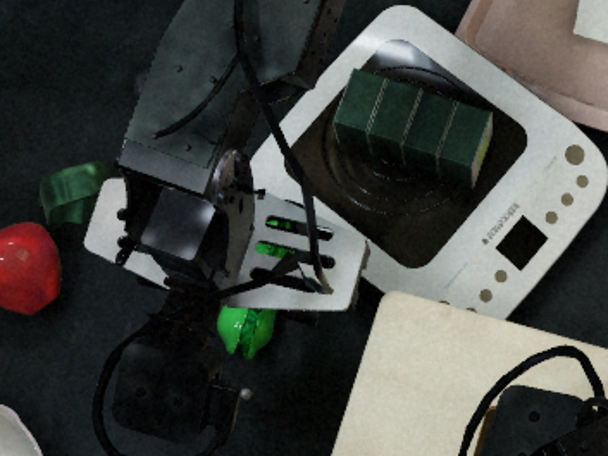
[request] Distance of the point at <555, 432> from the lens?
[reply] 644 mm
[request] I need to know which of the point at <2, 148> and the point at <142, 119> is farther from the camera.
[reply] the point at <2, 148>
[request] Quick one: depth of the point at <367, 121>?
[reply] 839 mm
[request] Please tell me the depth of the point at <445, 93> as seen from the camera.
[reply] 879 mm
